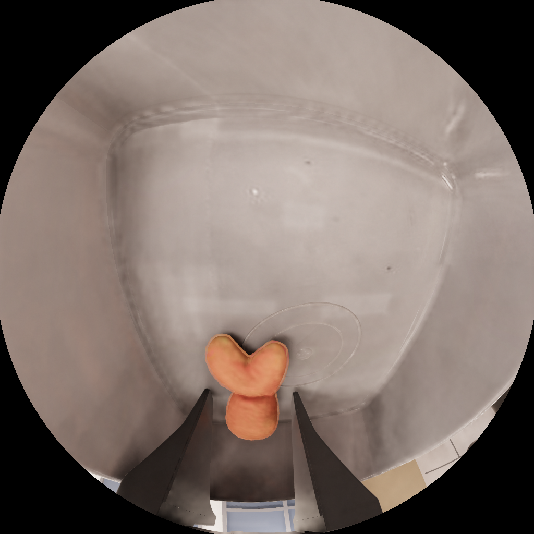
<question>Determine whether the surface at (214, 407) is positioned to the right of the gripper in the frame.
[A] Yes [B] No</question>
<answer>[B] No</answer>
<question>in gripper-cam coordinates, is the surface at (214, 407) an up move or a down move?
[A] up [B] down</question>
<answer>[B] down</answer>
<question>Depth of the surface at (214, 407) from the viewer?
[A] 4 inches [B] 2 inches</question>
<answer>[A] 4 inches</answer>
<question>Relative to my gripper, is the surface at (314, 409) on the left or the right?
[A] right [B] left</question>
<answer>[A] right</answer>
